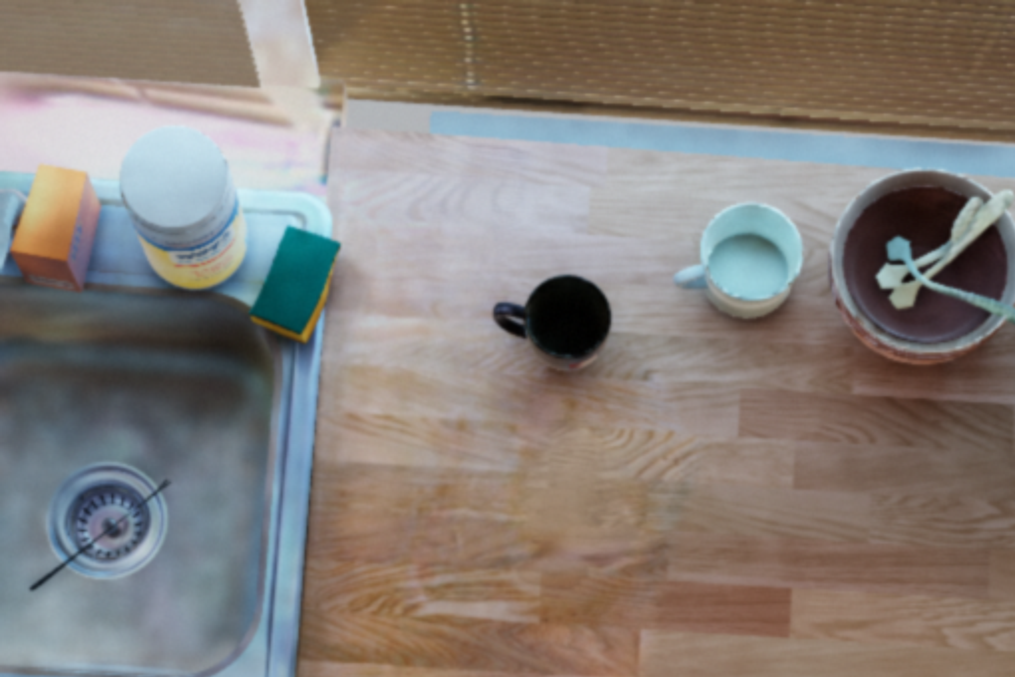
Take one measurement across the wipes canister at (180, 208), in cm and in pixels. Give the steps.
Actual size: about 10.5 cm
Endpoints: (133, 224), (236, 190)
Apparent size = sqrt((236 - 133)^2 + (224 - 190)^2) = 108 px
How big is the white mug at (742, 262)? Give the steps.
Actual size: about 11.7 cm
Endpoints: (719, 308), (770, 207)
Apparent size = sqrt((770 - 719)^2 + (308 - 207)^2) = 113 px
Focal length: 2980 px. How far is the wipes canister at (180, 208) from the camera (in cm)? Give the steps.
Depth = focal length * actual size / apparent size = 2980 * 10.5 / 108 = 289.7 cm
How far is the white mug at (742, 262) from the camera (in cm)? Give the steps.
Depth = focal length * actual size / apparent size = 2980 * 11.7 / 113 = 308.5 cm
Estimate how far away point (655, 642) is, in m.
2.94
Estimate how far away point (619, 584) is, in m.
2.95
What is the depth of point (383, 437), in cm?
297.2
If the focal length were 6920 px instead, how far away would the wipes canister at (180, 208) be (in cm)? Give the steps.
Depth = focal length * actual size / apparent size = 6920 * 10.5 / 108 = 672.8 cm
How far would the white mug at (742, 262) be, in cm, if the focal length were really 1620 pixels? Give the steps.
Depth = focal length * actual size / apparent size = 1620 * 11.7 / 113 = 167.7 cm
